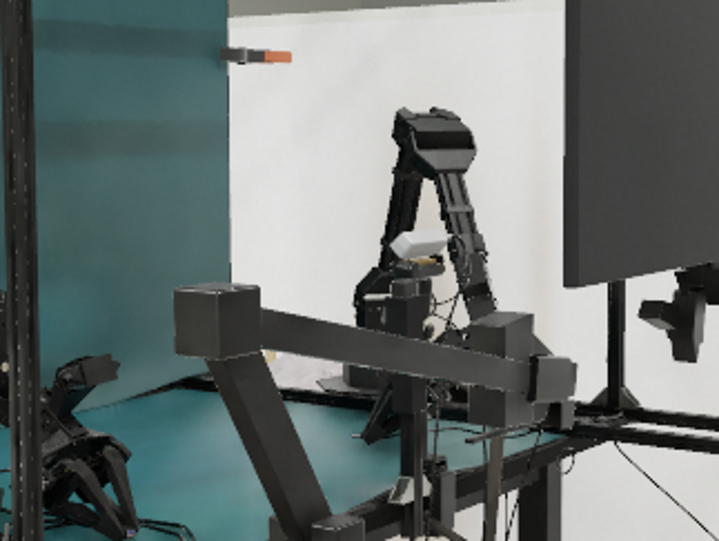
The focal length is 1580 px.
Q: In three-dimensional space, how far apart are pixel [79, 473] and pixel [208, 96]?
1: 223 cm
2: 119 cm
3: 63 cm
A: 2: 119 cm
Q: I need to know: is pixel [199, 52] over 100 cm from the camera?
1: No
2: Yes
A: 2: Yes
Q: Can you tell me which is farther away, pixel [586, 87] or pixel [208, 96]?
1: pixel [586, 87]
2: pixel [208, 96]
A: 2: pixel [208, 96]
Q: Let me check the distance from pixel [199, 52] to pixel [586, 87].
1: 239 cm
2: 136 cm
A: 2: 136 cm
